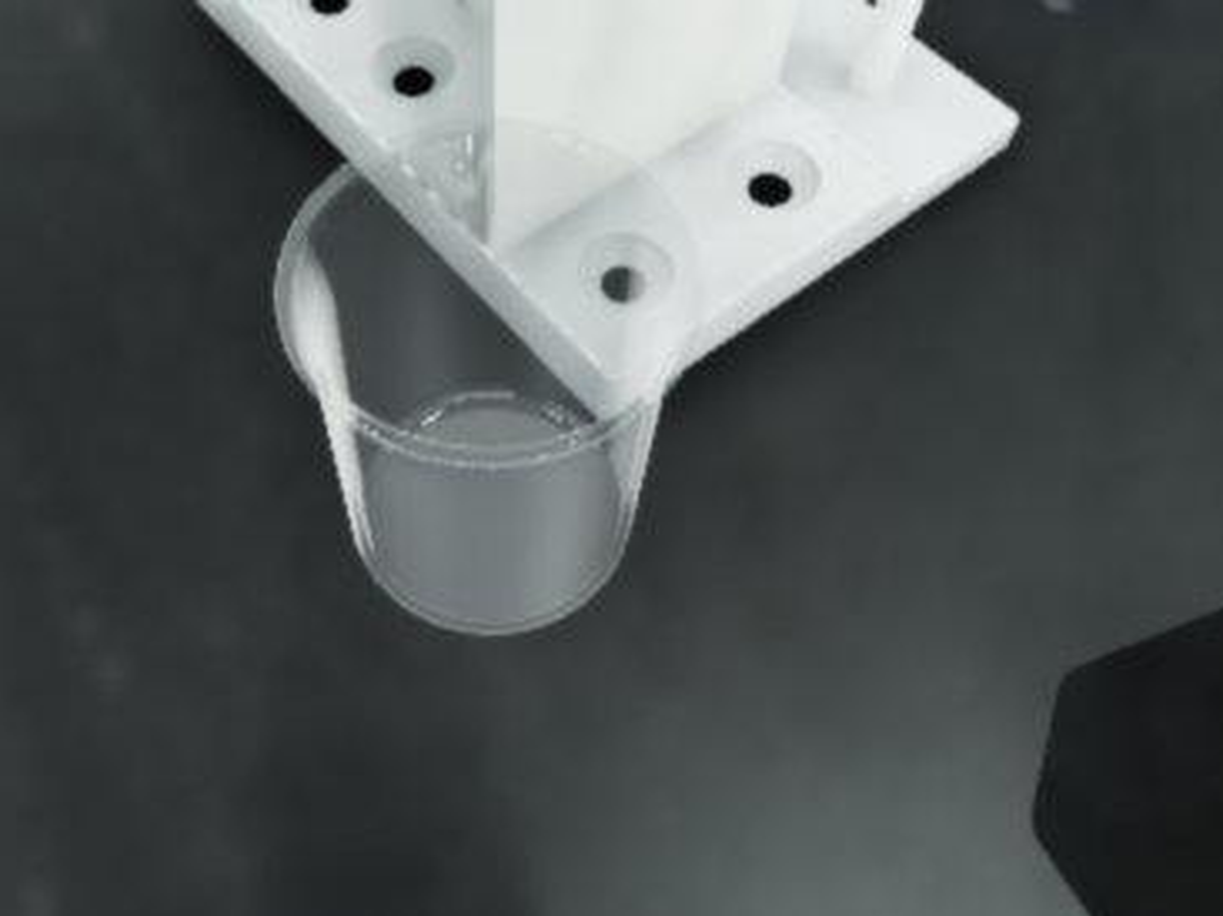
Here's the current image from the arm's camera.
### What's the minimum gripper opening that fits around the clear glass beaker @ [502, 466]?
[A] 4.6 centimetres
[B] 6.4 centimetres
A

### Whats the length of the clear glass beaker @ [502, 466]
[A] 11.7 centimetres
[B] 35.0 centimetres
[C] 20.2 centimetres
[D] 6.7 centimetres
D

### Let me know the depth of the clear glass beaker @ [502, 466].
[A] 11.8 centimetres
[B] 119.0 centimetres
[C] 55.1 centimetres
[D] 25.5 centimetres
A

